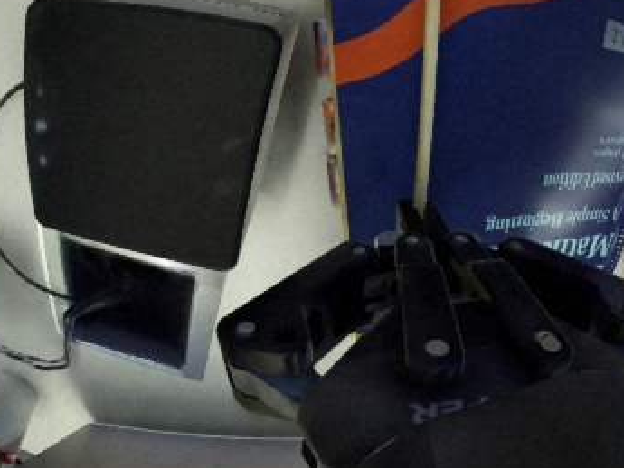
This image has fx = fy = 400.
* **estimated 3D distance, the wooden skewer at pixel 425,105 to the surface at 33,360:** 479 millimetres
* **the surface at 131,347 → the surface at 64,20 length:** 300 millimetres
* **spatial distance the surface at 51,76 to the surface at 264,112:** 98 millimetres
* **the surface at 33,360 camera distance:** 374 millimetres
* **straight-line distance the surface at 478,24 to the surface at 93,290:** 331 millimetres
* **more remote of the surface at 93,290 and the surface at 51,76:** the surface at 93,290
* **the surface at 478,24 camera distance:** 143 millimetres
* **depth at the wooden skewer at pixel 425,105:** 132 millimetres
